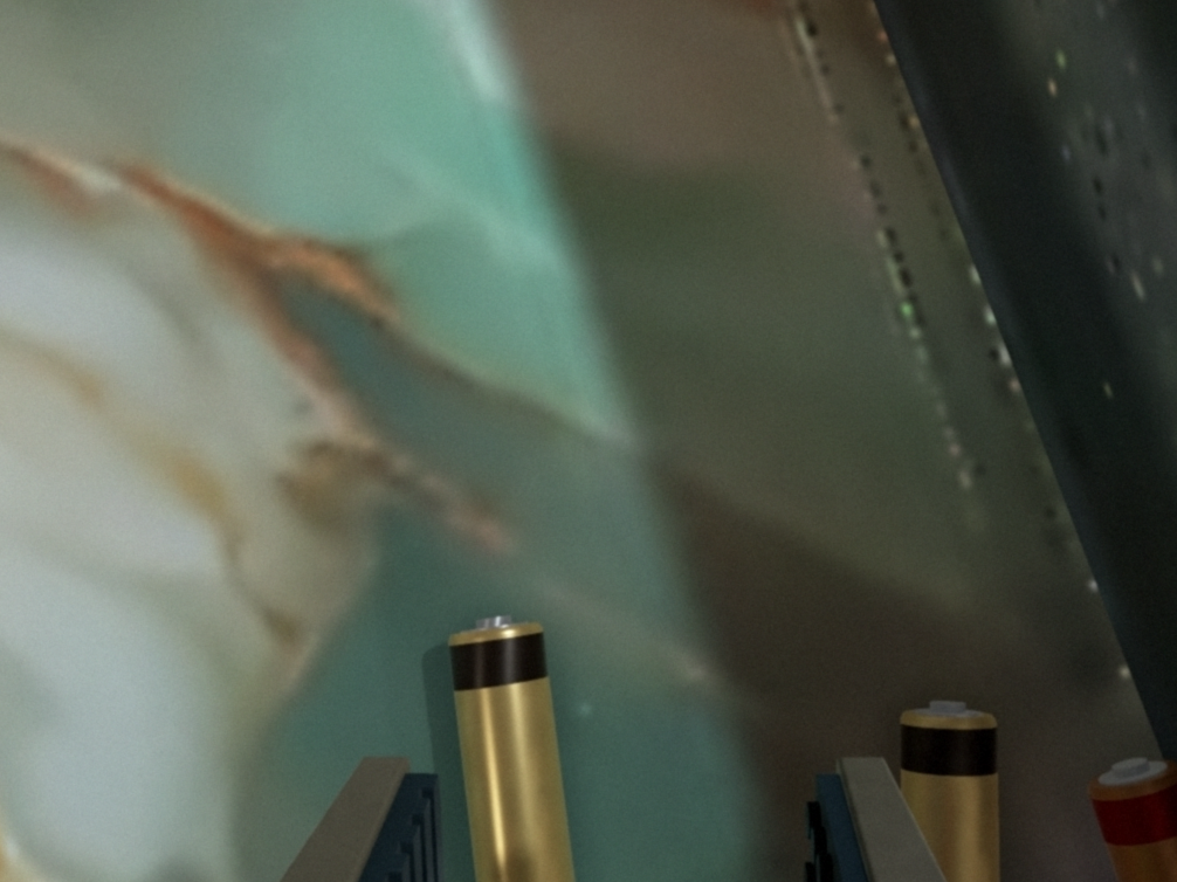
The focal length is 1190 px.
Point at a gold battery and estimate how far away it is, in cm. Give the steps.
Position in the image: (495, 752)
Edge pixels: (466, 805), (563, 793)
Size in the image = sqrt((563 - 466)^2 + (805 - 793)^2) = 98 px
True size ≈ 1.4 cm
Distance from the camera = focal length * true size / size in the image = 1190 * 1.4 / 98 = 17.0 cm
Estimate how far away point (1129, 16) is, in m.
0.123
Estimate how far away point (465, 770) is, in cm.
16.9
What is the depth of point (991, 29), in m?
0.156
